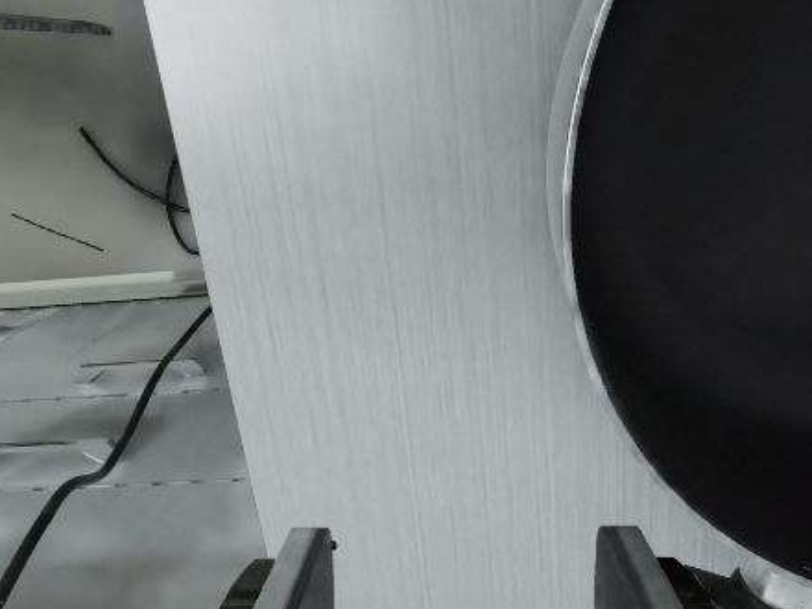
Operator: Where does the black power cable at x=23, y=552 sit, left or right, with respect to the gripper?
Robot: left
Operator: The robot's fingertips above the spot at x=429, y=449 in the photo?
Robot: no
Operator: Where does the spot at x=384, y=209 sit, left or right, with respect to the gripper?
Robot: left
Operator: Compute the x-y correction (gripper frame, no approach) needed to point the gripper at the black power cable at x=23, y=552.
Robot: left 26.4 cm, down 15.6 cm
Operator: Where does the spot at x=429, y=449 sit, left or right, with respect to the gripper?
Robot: left
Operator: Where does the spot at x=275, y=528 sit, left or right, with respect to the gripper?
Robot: left
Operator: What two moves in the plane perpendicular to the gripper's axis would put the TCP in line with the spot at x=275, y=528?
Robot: left 8.7 cm, down 9.7 cm
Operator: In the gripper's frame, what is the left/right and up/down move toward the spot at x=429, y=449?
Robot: left 1.3 cm, down 5.2 cm
